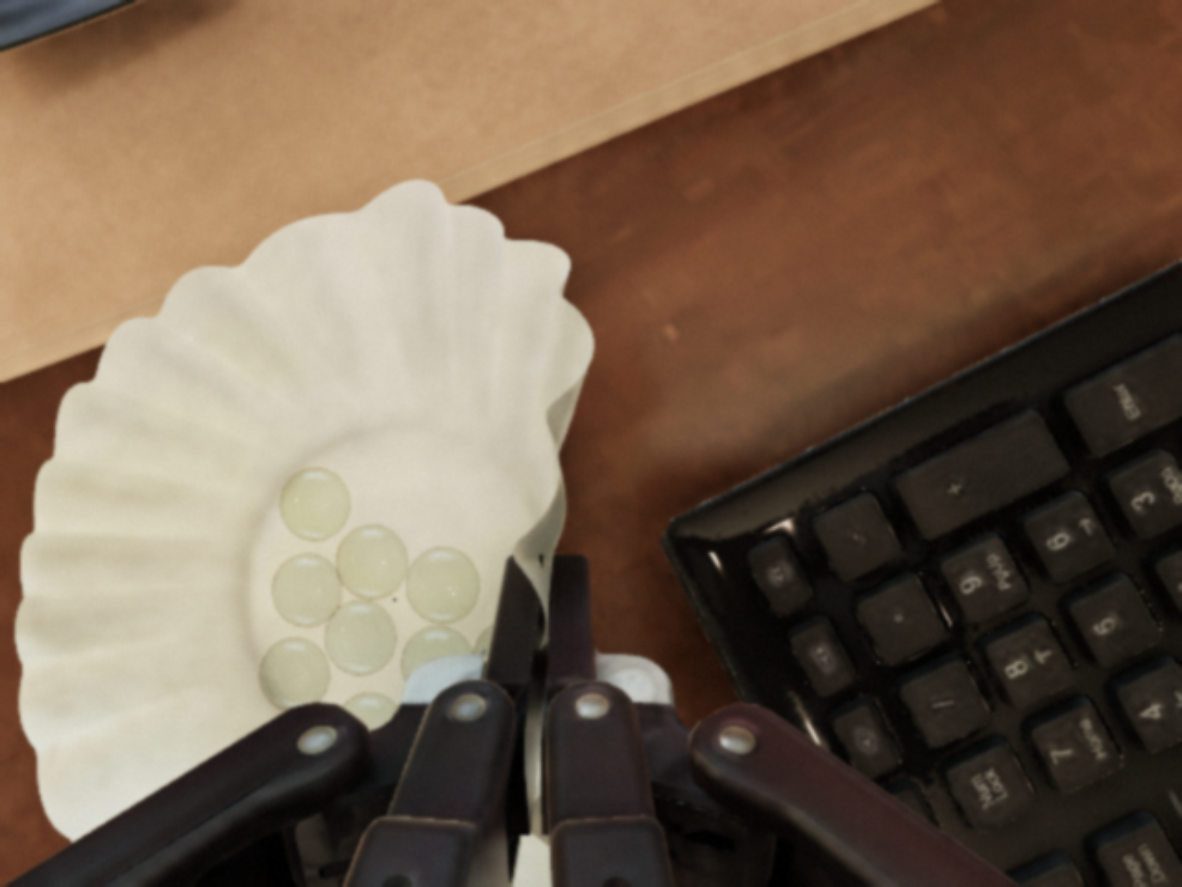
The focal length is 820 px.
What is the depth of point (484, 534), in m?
0.197
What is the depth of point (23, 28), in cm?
19.4
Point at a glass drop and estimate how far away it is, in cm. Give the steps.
Pixel: (440, 583)
Endpoints: (415, 558), (469, 611)
Span in the image = √((469 - 415)² + (611 - 558)²) = 76 px
Physical span ≈ 1.8 cm
Depth = focal length · physical span / span in the image = 820 · 1.8 / 76 = 19.4 cm
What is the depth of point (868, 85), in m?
0.197
